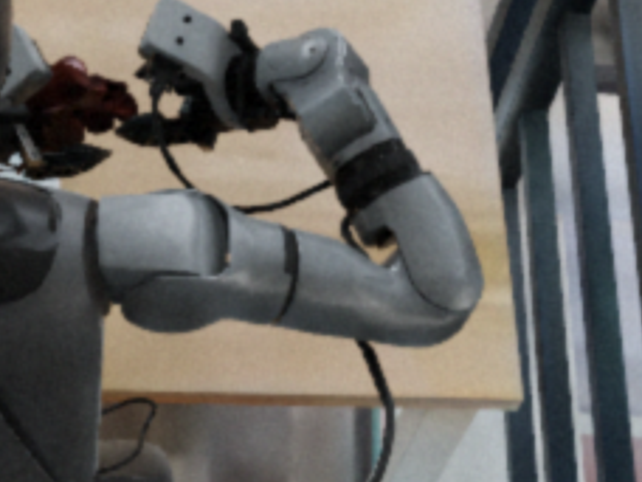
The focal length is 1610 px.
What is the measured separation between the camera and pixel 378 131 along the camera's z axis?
3.677 ft

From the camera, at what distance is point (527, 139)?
1909 mm

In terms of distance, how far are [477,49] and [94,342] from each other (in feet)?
2.196

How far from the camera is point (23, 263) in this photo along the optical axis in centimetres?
96.4

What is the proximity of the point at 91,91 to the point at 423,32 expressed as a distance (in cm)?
42.3

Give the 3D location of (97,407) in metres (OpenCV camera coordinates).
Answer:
(-0.148, 0.110, 1.062)

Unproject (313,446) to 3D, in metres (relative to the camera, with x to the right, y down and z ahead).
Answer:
(-0.009, 0.275, 2.143)

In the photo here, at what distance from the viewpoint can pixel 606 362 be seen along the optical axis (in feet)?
5.121

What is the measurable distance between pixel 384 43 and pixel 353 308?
544 millimetres

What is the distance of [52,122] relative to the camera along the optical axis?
4.112 feet

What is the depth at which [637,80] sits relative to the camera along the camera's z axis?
4.990ft

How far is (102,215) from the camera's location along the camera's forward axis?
100.8 centimetres

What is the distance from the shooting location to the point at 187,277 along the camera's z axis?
0.997m

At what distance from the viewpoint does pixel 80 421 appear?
1053 mm

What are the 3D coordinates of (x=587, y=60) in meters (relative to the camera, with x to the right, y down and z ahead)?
(0.288, -0.194, 1.753)
